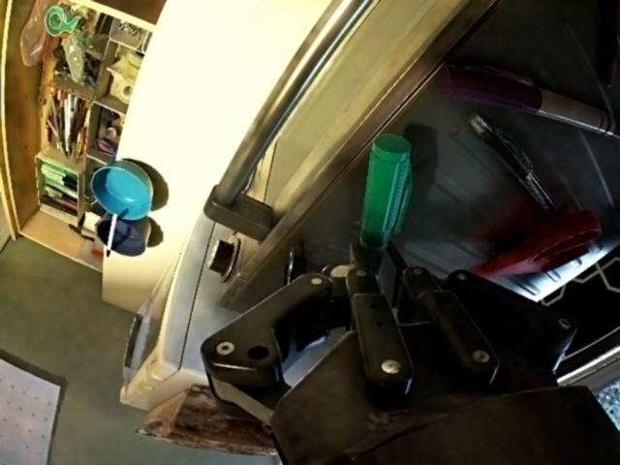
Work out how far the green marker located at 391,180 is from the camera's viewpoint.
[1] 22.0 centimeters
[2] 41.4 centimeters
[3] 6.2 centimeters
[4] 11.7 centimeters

4

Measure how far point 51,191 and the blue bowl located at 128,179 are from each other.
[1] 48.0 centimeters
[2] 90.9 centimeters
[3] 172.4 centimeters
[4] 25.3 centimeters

1

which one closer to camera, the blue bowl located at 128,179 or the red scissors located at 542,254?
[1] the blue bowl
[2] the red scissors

2

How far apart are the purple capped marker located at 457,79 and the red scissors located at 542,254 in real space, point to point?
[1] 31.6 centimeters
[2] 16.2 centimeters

2

